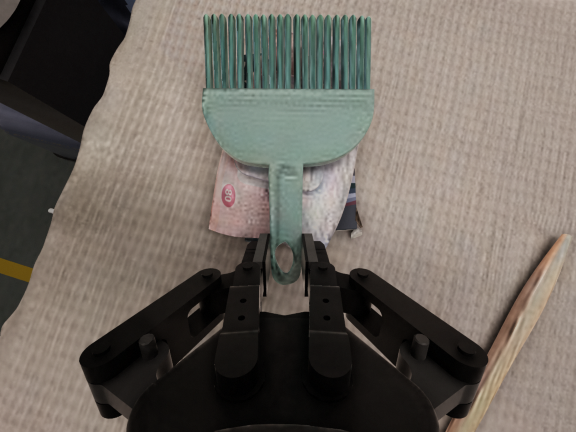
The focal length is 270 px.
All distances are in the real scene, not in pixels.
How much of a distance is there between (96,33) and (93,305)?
0.325 m

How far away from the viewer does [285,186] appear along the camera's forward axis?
0.172m

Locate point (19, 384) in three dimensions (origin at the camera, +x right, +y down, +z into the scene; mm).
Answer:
(-223, 140, 222)

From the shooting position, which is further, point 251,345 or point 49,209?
point 49,209

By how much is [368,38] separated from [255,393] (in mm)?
216

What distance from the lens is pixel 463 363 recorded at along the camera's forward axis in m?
0.082

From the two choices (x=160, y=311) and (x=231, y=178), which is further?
(x=231, y=178)

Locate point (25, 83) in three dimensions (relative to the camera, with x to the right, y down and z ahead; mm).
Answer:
(-267, -136, 273)

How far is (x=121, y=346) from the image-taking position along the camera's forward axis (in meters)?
0.088

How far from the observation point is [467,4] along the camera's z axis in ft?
0.847

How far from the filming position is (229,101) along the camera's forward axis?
179 mm

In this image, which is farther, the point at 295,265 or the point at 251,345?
the point at 295,265

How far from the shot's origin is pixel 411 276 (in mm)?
230

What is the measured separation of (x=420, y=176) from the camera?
239mm

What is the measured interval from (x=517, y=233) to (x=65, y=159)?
105.4 centimetres

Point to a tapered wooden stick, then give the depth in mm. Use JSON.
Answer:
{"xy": [522, 328], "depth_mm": 206}

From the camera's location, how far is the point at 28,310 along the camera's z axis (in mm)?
229

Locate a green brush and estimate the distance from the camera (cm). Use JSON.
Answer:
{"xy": [250, 119], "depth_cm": 17.8}

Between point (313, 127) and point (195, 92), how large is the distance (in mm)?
141
